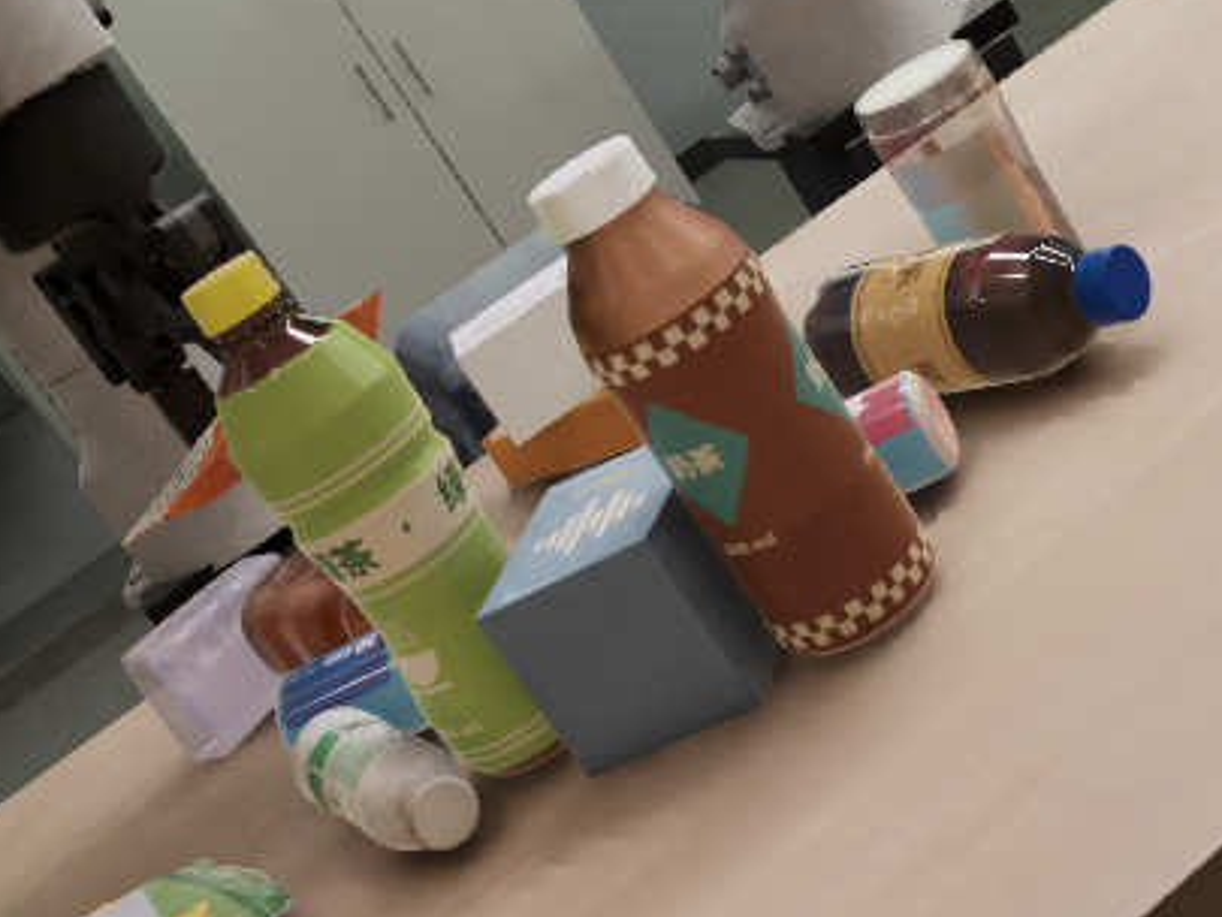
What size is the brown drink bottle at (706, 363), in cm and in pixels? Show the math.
Real span ≈ 16.0 cm
Edges: (609, 220), (886, 627)
Span in the image = √((886 − 609)² + (627 − 220)²) = 492 px
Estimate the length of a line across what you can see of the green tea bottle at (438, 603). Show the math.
Real span ≈ 18.6 cm
Edges: (250, 314), (542, 761)
Span in the image = √((542 − 250)² + (761 − 314)²) = 534 px
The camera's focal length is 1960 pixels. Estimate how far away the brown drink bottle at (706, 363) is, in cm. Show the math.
Depth = focal length × real span ÷ span in the image = 1960 × 16.0 ÷ 492 = 63.7 cm
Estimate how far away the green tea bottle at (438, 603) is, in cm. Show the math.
Depth = focal length × real span ÷ span in the image = 1960 × 18.6 ÷ 534 = 68.3 cm
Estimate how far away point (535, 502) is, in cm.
97.4
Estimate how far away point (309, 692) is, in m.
0.778
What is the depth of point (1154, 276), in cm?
78.7
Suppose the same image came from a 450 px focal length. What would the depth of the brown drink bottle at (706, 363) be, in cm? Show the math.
Depth = focal length × real span ÷ span in the image = 450 × 16.0 ÷ 492 = 14.6 cm
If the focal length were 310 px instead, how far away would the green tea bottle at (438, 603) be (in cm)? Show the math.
Depth = focal length × real span ÷ span in the image = 310 × 18.6 ÷ 534 = 10.8 cm
